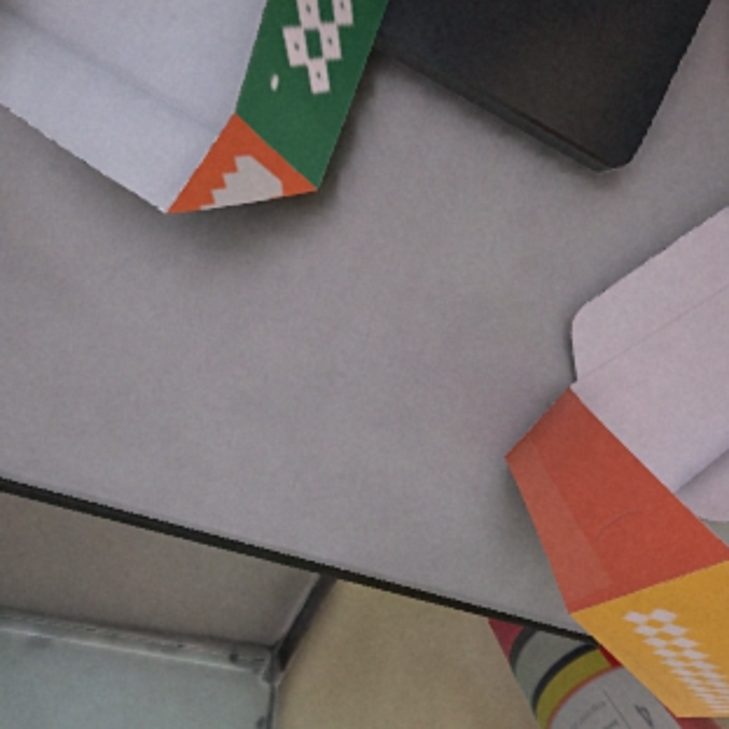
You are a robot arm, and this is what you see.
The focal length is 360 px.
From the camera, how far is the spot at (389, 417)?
about 16.6 cm

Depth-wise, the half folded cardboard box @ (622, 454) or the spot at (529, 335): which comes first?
the half folded cardboard box @ (622, 454)

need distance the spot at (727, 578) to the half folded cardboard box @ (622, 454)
about 4.0 cm

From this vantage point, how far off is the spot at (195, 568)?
about 111.9 cm

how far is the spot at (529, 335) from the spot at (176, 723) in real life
about 159.9 cm

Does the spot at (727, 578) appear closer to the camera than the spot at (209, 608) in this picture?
yes

